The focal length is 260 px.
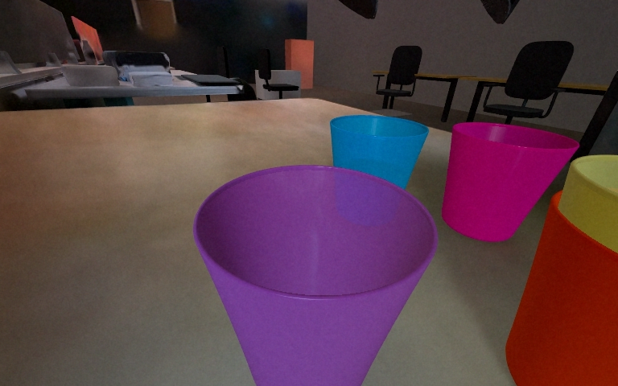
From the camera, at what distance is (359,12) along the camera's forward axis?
195 millimetres

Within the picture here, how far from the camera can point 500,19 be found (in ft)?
0.624

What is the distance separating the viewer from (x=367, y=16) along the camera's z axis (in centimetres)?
19.0

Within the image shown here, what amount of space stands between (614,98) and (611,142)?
0.073m

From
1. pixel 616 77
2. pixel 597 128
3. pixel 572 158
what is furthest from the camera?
pixel 572 158

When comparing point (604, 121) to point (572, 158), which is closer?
point (604, 121)

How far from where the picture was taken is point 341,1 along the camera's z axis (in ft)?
0.673

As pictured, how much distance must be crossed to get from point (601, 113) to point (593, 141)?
4.7 centimetres

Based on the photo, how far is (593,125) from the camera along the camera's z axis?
455 mm

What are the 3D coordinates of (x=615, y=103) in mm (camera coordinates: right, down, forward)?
(513, -150, 428)

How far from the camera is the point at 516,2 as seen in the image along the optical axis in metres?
0.183

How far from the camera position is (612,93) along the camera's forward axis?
16.87 inches

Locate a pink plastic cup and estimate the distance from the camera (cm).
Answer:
(508, 173), 17.6 cm

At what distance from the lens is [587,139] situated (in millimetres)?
465

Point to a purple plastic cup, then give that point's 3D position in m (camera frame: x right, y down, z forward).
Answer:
[308, 280], at (0.000, 0.050, 0.146)

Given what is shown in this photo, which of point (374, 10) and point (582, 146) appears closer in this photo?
point (374, 10)

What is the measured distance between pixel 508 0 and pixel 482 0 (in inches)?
1.46

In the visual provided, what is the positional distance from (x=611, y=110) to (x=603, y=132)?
0.036 metres

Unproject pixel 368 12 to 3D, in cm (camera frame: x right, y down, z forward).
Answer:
(4.4, -13.2, 18.7)
